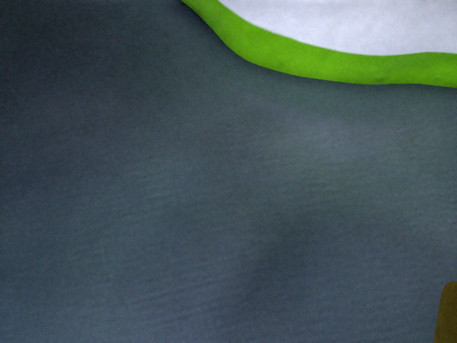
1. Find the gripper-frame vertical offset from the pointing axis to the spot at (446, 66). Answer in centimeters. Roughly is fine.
Up: 2 cm
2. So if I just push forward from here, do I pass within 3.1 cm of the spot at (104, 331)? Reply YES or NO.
NO
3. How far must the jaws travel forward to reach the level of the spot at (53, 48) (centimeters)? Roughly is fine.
About 12 cm
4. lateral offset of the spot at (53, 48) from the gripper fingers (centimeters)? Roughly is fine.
Left: 6 cm
